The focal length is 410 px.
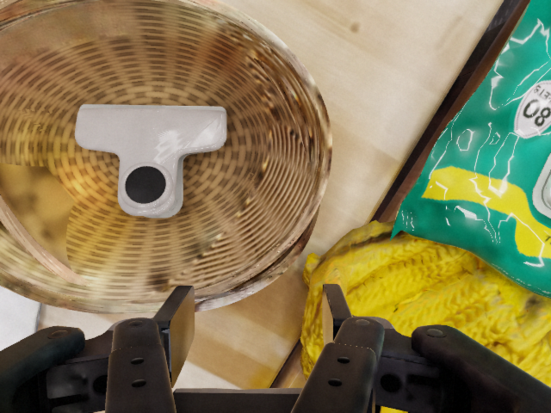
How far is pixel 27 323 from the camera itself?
0.303 m

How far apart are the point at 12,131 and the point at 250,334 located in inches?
8.24

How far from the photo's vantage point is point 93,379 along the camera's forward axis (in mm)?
109

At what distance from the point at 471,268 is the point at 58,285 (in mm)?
259

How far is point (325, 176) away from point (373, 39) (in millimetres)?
127

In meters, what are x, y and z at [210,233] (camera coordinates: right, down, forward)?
(-0.042, 0.017, 0.264)

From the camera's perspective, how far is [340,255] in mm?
290

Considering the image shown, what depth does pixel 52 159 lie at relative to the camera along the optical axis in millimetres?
267

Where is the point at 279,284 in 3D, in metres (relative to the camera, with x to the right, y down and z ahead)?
(0.003, 0.058, 0.309)

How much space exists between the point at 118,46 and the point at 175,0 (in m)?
0.055

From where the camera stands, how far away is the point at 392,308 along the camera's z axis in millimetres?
287

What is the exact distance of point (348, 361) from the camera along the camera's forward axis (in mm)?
87

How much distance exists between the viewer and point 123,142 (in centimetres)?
24.0

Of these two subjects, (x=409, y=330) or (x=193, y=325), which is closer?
(x=193, y=325)

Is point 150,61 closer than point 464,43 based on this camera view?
Yes

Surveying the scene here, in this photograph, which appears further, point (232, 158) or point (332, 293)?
point (232, 158)

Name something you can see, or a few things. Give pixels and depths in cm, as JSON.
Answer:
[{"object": "bag clip", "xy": [158, 178], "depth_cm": 23.4}, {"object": "wicker basket", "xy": [36, 191], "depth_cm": 25.8}]

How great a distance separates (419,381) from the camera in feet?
0.352
